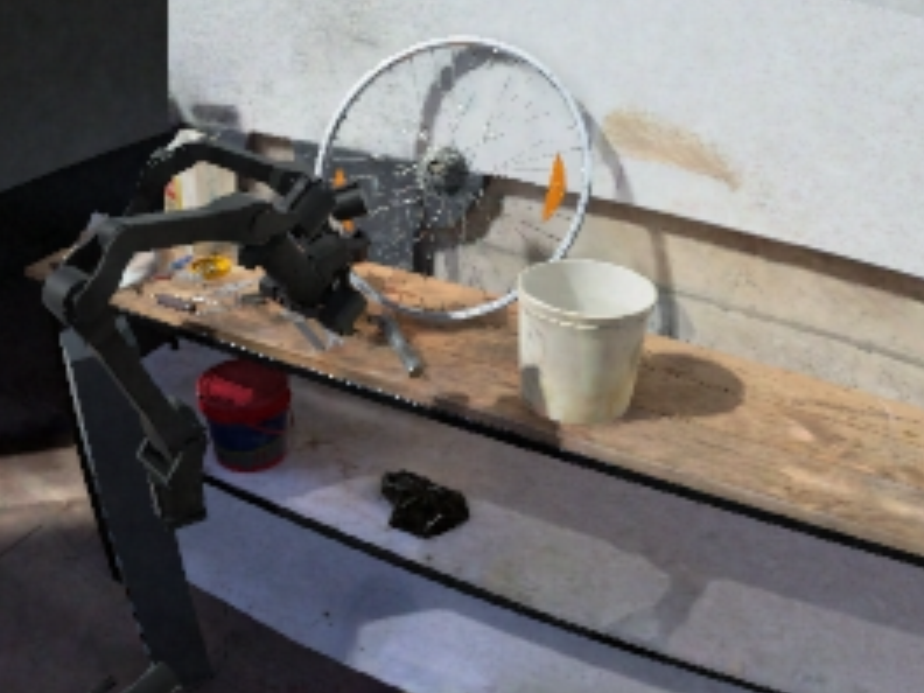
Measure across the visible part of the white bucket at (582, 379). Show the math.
True span ≈ 19.2 cm
Edge pixels: (521, 341), (644, 341)
Apparent span = 644 - 521 = 123 px
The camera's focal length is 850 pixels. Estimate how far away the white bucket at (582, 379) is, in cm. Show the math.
Distance = focal length * true span / apparent span = 850 * 19.2 / 123 = 132.7 cm
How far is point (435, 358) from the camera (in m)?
1.511
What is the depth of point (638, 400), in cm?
145.2
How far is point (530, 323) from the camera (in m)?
1.311
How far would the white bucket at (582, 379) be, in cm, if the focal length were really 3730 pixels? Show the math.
Distance = focal length * true span / apparent span = 3730 * 19.2 / 123 = 582.2 cm
